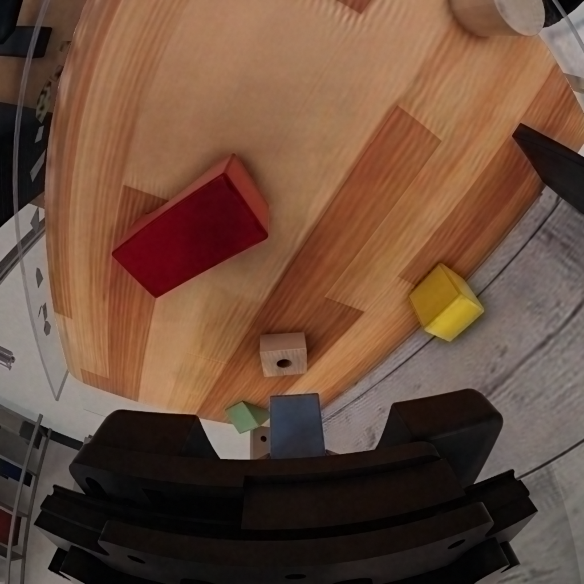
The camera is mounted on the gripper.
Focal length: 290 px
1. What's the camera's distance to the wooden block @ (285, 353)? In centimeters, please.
17.5 cm
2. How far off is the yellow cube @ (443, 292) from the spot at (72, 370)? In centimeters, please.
30.6 cm
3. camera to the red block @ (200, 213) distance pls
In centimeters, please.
9.4 cm
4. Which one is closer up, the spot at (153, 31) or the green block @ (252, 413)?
the spot at (153, 31)
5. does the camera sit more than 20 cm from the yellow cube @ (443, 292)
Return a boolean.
false
